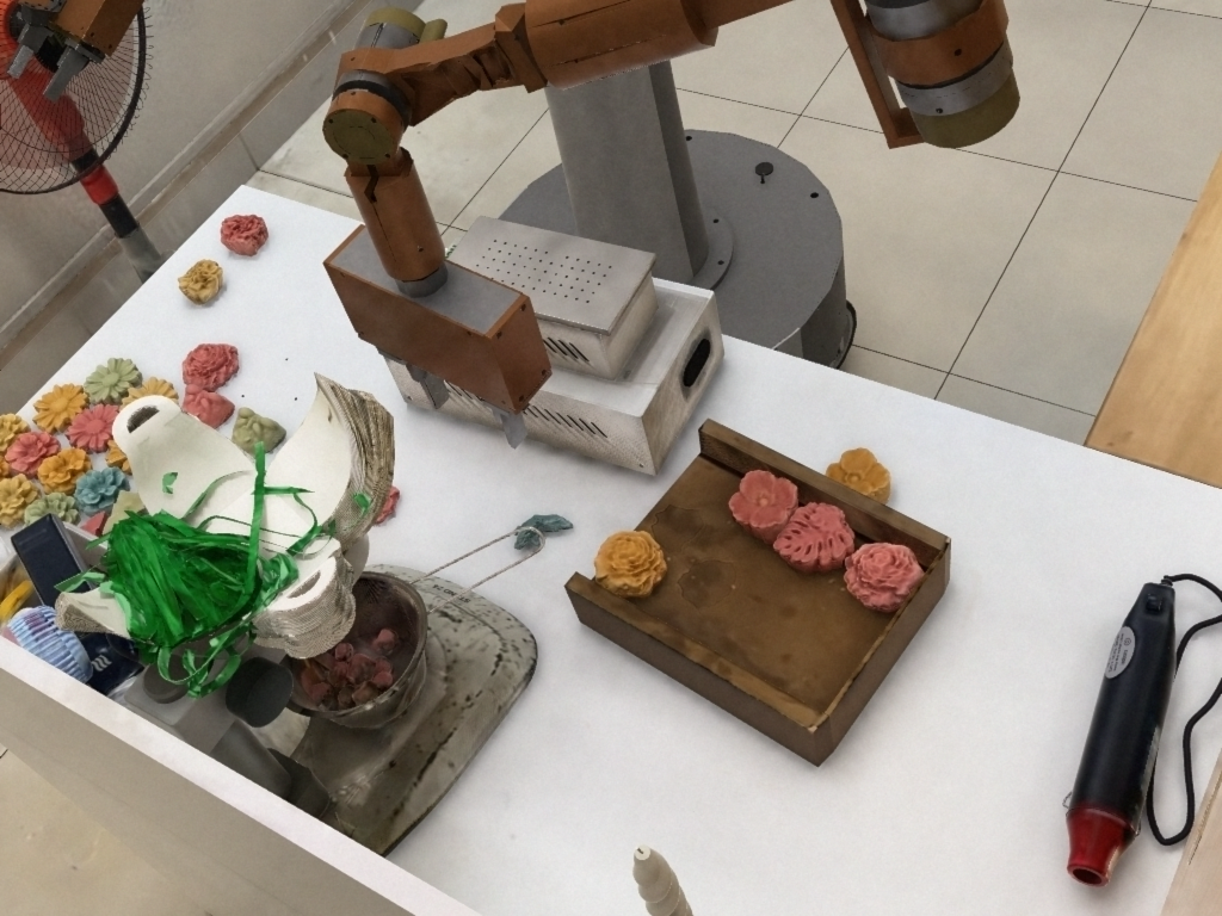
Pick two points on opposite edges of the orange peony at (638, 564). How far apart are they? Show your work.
Physical size ~ 5.6 cm
Endpoints: (594, 564), (665, 564)
Apparent size = 665 - 594 = 71 px
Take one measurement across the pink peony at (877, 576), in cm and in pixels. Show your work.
Physical size ~ 5.2 cm
Endpoints: (859, 601), (900, 545)
Apparent size = sqrt((900 - 859)**2 + (601 - 545)**2) = 69 px
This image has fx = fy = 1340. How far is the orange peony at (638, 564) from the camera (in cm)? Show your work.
Distance = focal length * physical size / apparent size = 1340 * 5.6 / 71 = 105.7 cm
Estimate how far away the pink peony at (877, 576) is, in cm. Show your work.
Distance = focal length * physical size / apparent size = 1340 * 5.2 / 69 = 101.0 cm
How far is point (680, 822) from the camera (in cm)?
95.3
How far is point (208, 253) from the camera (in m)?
1.437
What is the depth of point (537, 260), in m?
1.116
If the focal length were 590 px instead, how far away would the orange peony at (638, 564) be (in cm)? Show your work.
Distance = focal length * physical size / apparent size = 590 * 5.6 / 71 = 46.5 cm
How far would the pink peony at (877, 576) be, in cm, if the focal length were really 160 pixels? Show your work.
Distance = focal length * physical size / apparent size = 160 * 5.2 / 69 = 12.1 cm
